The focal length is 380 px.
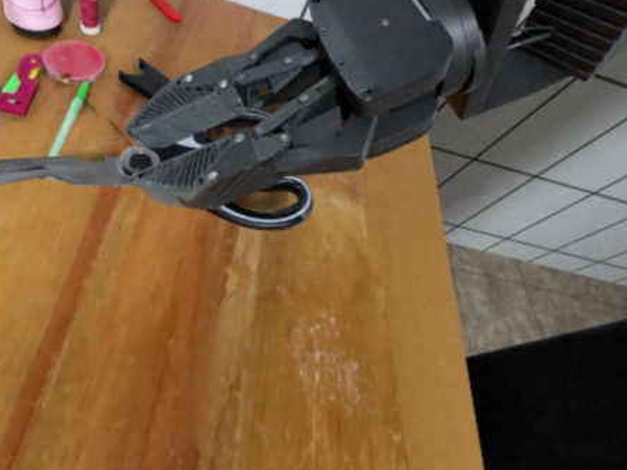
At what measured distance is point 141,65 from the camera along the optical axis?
336mm

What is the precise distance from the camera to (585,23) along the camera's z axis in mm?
213

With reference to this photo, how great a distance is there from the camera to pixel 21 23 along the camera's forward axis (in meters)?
0.289

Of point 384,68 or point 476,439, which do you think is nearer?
point 384,68

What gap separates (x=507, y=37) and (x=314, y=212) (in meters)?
0.201

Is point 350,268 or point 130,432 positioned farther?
point 350,268

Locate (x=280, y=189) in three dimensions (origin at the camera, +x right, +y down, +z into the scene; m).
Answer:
(-0.028, -0.033, 0.263)

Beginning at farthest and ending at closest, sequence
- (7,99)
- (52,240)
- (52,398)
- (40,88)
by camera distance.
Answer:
1. (40,88)
2. (7,99)
3. (52,240)
4. (52,398)

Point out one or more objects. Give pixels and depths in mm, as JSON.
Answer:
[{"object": "black notched tapered slab", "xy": [144, 86], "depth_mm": 322}, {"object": "pinkish-red round disc", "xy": [69, 54], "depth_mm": 303}]

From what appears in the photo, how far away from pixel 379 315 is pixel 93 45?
374 millimetres

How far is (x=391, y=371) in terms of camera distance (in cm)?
31.5

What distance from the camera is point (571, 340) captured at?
0.460 metres

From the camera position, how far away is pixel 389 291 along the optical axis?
0.350 m

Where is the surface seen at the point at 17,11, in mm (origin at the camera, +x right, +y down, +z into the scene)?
(-274, -208, 281)

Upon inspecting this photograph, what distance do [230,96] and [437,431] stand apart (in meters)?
0.275

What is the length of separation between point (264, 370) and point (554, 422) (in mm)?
347

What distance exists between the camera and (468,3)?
181 millimetres

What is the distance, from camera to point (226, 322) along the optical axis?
0.271 m
